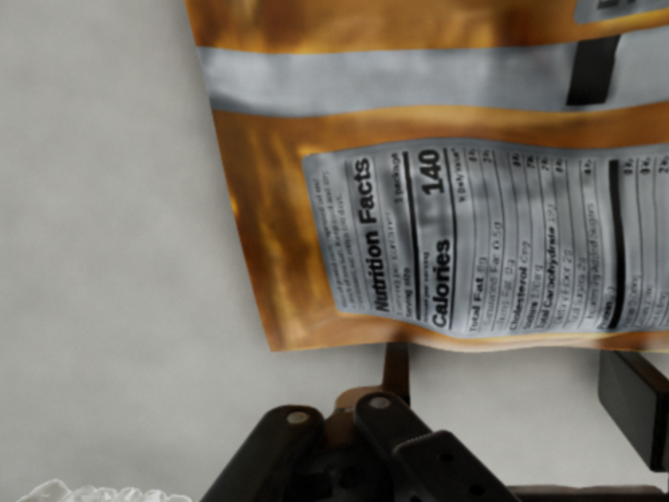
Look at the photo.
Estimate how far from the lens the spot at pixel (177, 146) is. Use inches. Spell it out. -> Six inches.
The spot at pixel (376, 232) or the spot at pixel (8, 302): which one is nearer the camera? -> The spot at pixel (376, 232).
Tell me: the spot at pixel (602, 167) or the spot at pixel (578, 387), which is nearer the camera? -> The spot at pixel (602, 167).
